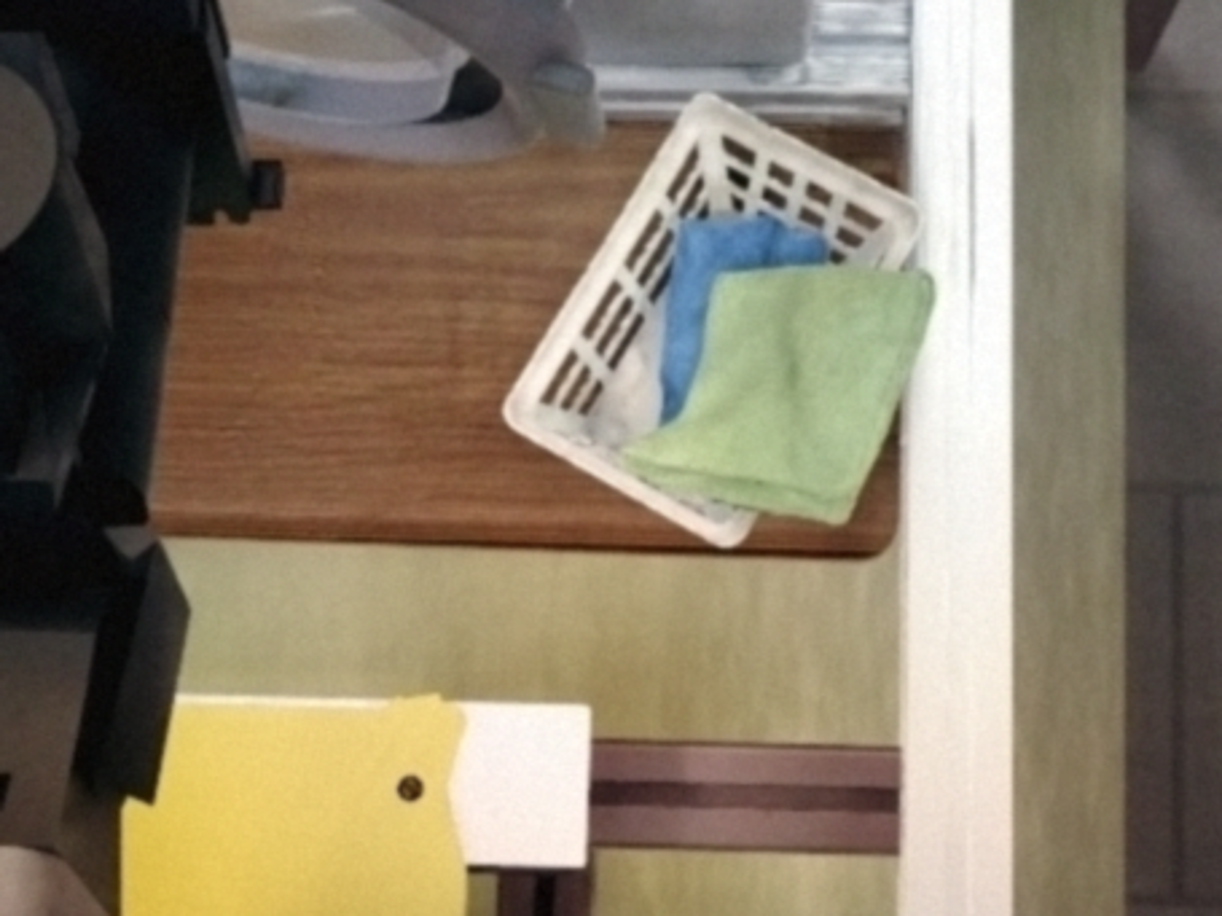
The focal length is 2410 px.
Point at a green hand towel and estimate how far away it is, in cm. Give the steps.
Position in the image: (807, 388)
Endpoints: (729, 504), (825, 265)
Apparent size = sqrt((825 - 729)^2 + (504 - 265)^2) = 258 px
Actual size ≈ 9.9 cm
Distance = focal length * actual size / apparent size = 2410 * 9.9 / 258 = 92.5 cm
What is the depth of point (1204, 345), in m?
1.820
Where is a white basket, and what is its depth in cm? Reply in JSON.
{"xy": [616, 423], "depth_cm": 93.9}
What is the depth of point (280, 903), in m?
0.815
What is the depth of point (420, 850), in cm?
81.7
